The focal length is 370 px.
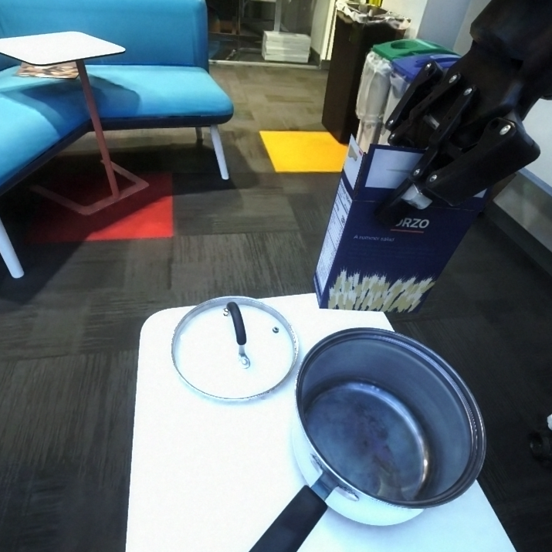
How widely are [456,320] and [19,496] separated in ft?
4.874

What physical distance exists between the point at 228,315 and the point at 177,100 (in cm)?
153.9

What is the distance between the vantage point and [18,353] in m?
1.137

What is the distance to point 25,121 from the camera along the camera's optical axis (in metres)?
1.319

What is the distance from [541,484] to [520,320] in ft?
2.192

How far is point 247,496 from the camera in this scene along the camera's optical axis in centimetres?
36.1

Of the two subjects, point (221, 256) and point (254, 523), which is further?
point (221, 256)

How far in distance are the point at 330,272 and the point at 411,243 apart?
0.244ft

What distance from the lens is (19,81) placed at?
5.262 feet

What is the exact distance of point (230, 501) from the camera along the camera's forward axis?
0.356 metres

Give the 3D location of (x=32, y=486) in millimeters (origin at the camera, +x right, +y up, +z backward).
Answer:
(-590, -512, -880)

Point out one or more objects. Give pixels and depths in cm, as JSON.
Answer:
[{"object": "clear glass pot lid", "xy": [209, 337], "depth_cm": 46.5}, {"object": "saucepan", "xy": [378, 408], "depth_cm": 43.9}]

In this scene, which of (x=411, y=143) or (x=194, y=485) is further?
(x=194, y=485)

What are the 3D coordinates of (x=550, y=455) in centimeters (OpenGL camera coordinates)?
(76.7, -50.3, -102.6)

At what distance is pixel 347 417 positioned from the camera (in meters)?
0.427

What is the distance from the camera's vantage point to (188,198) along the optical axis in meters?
1.897

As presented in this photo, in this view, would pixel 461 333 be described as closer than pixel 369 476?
No

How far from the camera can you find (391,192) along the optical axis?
0.931 ft
